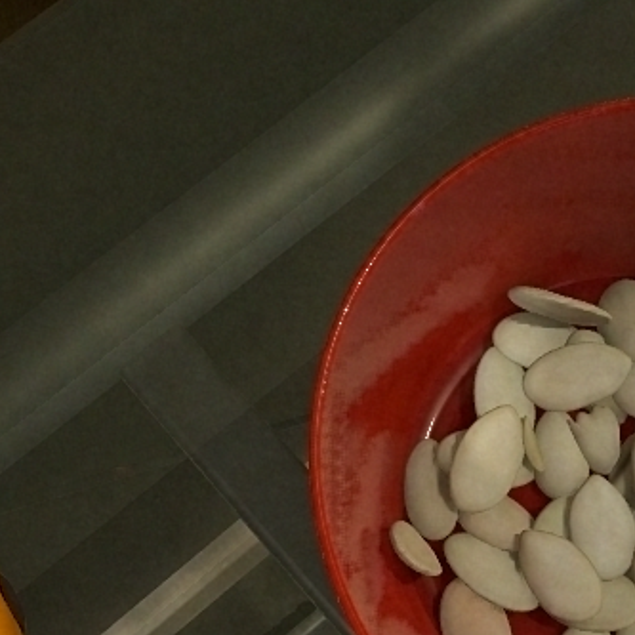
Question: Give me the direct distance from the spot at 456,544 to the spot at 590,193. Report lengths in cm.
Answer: Close to 6.8 cm.

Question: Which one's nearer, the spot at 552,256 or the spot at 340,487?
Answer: The spot at 340,487 is the nearer one.

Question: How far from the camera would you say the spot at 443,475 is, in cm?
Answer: Looks like 23.2 cm.

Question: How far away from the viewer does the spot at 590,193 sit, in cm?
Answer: About 22.4 cm.

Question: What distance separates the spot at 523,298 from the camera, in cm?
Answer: It's roughly 23.5 cm from the lens.

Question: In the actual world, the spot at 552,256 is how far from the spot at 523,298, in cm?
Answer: The distance is about 1.0 cm.

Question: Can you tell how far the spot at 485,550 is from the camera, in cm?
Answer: 22.7 cm.

